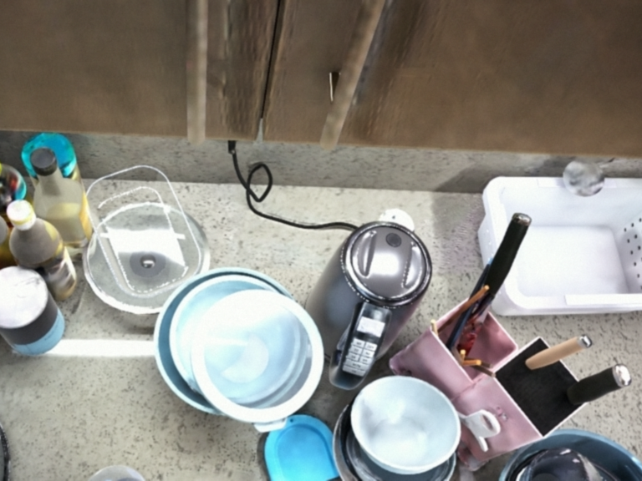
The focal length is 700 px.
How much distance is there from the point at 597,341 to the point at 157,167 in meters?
0.79

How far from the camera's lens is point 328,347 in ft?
3.47

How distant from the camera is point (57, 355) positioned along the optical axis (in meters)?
1.03

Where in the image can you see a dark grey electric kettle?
(355, 315)

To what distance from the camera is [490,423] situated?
0.96 meters

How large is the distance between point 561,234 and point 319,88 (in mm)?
888

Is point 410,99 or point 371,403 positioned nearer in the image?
point 410,99

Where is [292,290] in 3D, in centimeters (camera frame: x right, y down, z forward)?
(-4.7, 8.1, 113.5)

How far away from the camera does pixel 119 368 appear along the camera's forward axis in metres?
1.04

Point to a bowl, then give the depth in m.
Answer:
(412,436), 1.003 m

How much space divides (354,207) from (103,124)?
0.73 meters

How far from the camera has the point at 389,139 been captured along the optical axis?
562mm

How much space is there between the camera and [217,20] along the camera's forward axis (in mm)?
428

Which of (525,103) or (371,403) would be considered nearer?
(525,103)

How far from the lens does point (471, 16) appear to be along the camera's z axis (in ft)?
1.43

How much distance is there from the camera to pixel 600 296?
3.533 feet

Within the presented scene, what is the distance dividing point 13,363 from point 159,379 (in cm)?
21.2

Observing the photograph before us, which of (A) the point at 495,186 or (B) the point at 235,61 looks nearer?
(B) the point at 235,61

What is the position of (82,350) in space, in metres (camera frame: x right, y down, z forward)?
(-0.358, 0.165, 1.039)
